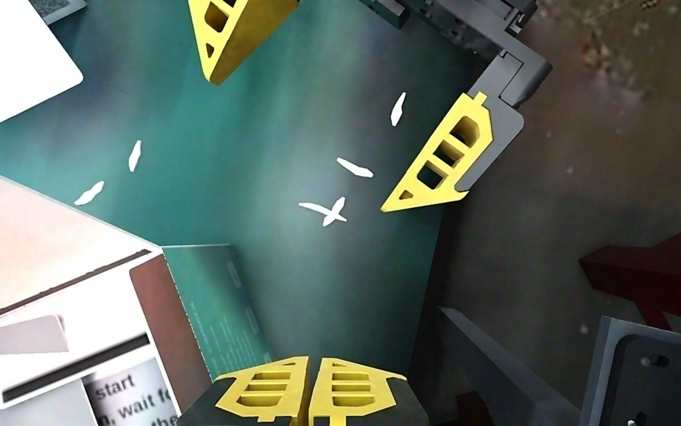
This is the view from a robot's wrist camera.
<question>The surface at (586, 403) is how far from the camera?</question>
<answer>About 11.3 inches.</answer>
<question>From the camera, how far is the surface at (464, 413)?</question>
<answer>About 36.4 inches.</answer>
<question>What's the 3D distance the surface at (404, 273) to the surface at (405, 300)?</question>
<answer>About 0.6 inches.</answer>
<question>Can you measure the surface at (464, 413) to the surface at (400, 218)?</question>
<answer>About 29.3 inches.</answer>
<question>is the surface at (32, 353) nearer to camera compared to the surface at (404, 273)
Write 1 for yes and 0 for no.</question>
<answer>1</answer>
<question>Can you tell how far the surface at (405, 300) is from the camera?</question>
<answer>About 11.4 inches.</answer>
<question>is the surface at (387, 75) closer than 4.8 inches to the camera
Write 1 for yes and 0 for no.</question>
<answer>0</answer>
